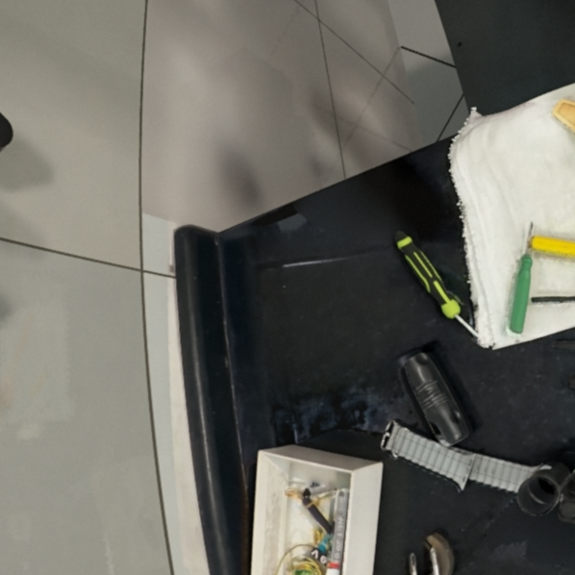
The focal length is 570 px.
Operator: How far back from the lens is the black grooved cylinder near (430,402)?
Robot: 0.425 metres
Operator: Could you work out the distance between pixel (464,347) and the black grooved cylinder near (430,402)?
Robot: 0.052 metres
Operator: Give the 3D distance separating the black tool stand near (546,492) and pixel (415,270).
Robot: 0.204 metres
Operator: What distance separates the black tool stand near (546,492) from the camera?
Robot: 0.348 metres
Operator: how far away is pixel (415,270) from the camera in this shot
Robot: 0.452 metres
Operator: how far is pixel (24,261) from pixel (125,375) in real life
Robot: 0.137 metres
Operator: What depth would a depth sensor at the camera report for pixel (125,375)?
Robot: 0.502 metres
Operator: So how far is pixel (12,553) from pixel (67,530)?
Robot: 0.055 metres
